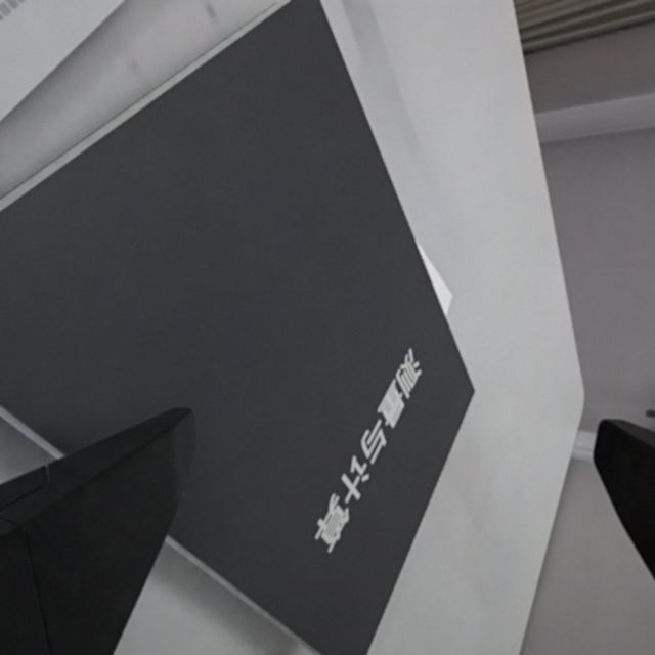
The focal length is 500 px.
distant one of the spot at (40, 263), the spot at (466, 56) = the spot at (466, 56)
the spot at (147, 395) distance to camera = 5.9 inches
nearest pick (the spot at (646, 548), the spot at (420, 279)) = the spot at (646, 548)
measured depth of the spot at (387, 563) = 10.4 inches
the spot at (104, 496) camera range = 2.9 inches
